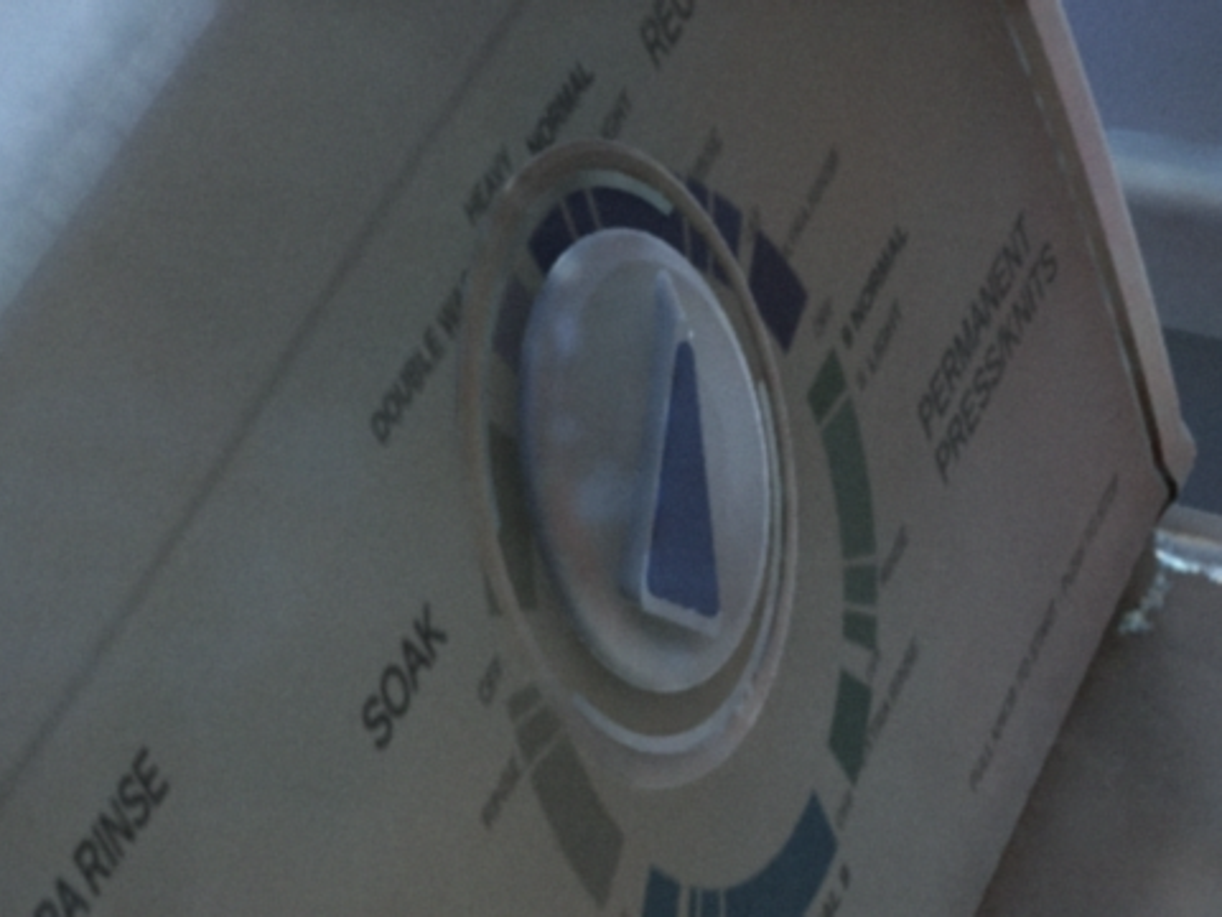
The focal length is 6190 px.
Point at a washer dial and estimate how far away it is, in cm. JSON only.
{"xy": [653, 482], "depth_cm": 67.9}
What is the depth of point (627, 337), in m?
0.684
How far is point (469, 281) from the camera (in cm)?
66.7
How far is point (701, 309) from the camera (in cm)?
69.9
